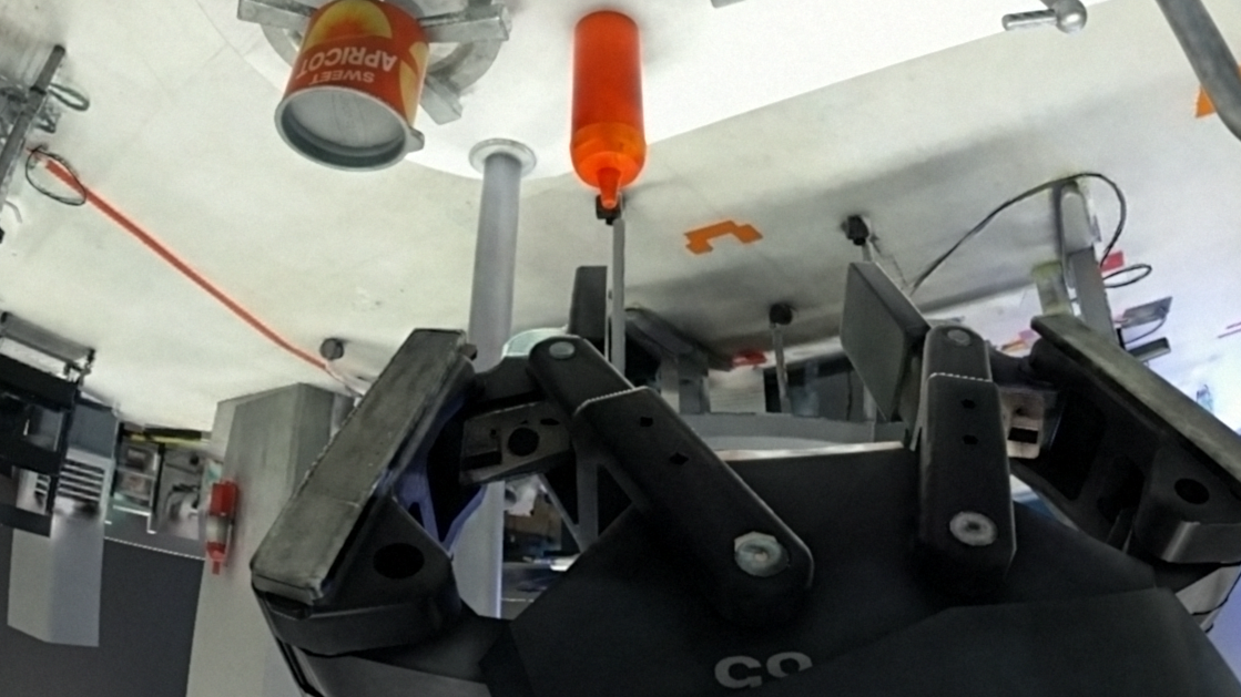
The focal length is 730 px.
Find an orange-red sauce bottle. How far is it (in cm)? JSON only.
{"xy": [597, 61], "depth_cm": 33.6}
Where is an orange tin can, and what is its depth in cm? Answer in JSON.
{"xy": [360, 41], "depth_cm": 30.2}
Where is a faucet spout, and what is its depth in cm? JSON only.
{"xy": [1221, 77], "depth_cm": 20.6}
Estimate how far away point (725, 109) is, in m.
0.426
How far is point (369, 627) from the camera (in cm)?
7.0
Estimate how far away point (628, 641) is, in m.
0.069
